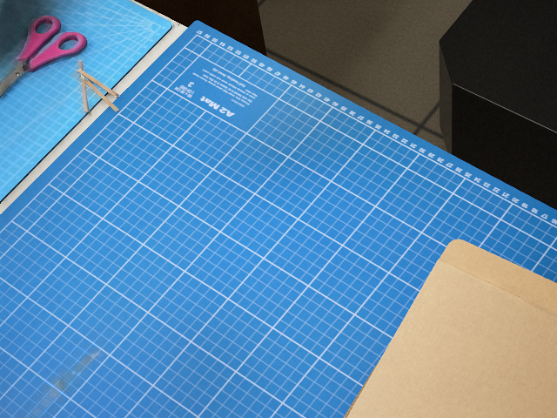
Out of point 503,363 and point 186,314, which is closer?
point 503,363

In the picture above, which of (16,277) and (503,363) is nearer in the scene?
(503,363)

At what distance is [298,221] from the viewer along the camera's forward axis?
1128mm

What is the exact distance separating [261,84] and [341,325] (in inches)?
10.91

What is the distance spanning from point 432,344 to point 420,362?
0.02 meters

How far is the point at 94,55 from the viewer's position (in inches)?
49.81

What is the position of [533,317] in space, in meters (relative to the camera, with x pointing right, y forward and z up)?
(0.190, 0.939, -0.081)

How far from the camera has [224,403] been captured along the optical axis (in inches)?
40.80

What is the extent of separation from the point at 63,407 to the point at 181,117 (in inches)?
12.23

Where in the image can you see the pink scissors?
(32,50)

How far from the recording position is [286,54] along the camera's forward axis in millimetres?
2218

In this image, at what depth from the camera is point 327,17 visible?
2255mm

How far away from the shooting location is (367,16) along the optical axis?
88.42 inches

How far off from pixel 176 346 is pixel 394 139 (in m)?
0.28

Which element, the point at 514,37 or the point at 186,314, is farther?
the point at 514,37

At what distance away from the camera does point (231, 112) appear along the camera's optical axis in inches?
47.46

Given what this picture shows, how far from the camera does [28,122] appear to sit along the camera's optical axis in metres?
1.23

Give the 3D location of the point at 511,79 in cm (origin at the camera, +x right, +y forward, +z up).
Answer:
(33.6, 181.9, 18.7)
